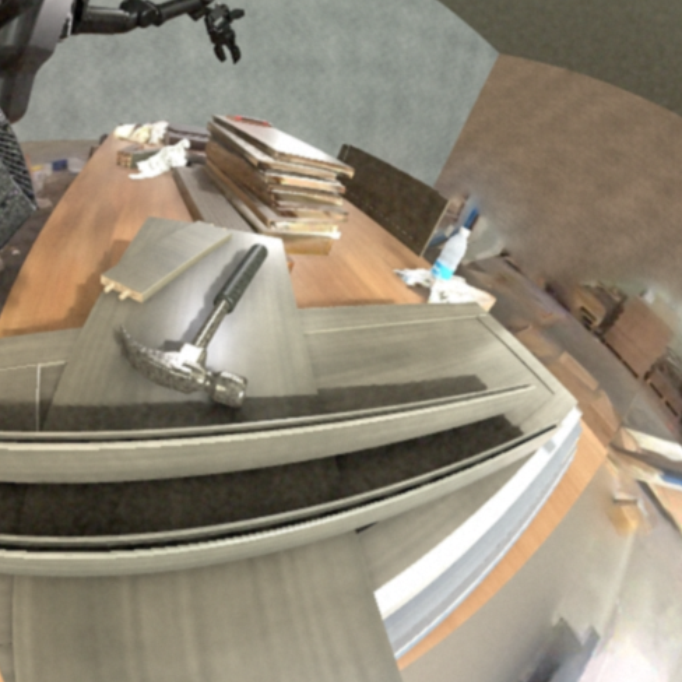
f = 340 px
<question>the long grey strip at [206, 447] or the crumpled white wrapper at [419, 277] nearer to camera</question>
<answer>the long grey strip</answer>
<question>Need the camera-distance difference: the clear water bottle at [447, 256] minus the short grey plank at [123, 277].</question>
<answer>65.1 cm</answer>
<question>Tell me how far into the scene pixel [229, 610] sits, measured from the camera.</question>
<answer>13.8 cm</answer>
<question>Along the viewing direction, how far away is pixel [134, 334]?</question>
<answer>26.5 cm</answer>
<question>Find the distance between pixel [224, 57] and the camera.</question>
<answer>96.6 cm</answer>
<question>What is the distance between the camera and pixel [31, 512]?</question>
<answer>12.3 cm</answer>
